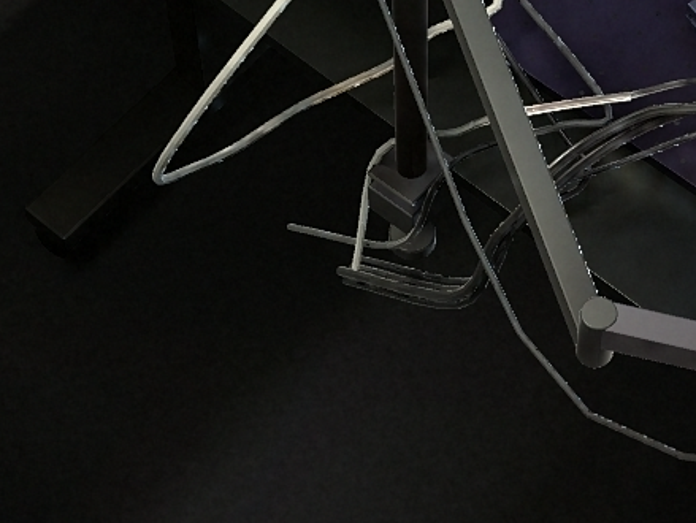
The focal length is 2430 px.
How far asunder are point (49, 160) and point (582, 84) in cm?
114.1

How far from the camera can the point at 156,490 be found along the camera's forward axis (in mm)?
2732

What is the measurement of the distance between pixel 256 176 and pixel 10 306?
33.6 cm

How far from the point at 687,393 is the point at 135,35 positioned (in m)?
0.830

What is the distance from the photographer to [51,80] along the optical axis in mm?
3013

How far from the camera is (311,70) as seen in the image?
1.992m

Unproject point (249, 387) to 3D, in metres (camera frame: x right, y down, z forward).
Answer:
(-0.113, 0.145, 2.795)

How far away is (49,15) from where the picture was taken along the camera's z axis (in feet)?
10.047

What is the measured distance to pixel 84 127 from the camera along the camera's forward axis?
297.7cm

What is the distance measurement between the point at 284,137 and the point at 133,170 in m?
0.222

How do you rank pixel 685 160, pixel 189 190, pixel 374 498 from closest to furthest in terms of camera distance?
pixel 685 160
pixel 374 498
pixel 189 190

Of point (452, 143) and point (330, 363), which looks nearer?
point (452, 143)

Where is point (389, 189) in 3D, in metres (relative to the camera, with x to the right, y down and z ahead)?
(0.033, -0.057, 1.922)

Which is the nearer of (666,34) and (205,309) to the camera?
(666,34)

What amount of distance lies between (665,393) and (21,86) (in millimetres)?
882

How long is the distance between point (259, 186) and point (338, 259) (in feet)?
0.461

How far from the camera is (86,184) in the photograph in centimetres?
282.4

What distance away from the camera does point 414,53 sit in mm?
1773

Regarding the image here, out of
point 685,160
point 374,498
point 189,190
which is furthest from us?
point 189,190

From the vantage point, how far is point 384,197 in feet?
6.372

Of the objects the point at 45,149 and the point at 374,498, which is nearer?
the point at 374,498

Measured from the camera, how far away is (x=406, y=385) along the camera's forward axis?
2.792 meters

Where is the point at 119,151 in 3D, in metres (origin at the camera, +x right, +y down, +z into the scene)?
(-0.267, -0.129, 2.845)
